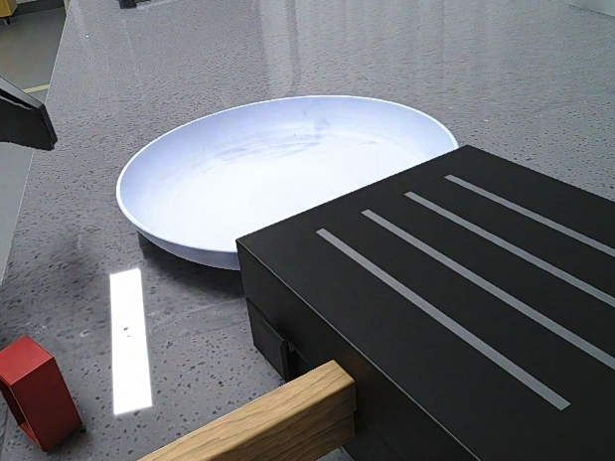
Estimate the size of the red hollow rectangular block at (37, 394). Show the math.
True size: about 4.7 cm
Endpoints: (11, 343), (61, 439)
Size in pixels = sqrt((61 - 11)^2 + (439 - 343)^2) = 108 px
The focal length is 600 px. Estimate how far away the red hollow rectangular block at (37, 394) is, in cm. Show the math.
Distance from the camera = focal length * true size / size in pixels = 600 * 4.7 / 108 = 26.1 cm
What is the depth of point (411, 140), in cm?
42.1
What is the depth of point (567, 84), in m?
0.507
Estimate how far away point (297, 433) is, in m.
0.200
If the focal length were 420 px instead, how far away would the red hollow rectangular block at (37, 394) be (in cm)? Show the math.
Distance from the camera = focal length * true size / size in pixels = 420 * 4.7 / 108 = 18.3 cm
